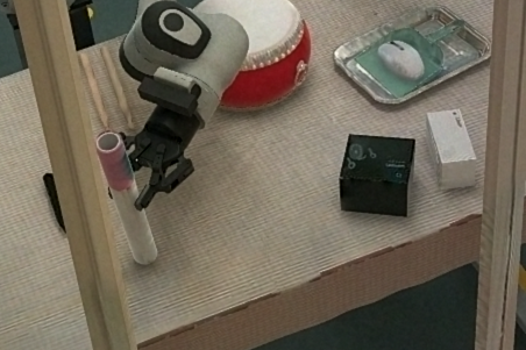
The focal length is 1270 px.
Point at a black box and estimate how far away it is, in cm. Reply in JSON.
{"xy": [376, 181], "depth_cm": 201.3}
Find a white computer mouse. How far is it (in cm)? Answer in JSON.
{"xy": [403, 55], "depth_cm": 227.2}
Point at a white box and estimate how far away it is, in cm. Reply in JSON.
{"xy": [448, 128], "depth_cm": 209.5}
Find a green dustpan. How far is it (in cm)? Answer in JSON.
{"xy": [431, 52], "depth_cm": 231.5}
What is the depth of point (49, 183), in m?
2.194
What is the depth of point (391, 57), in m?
2.279
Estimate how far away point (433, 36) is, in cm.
232.2
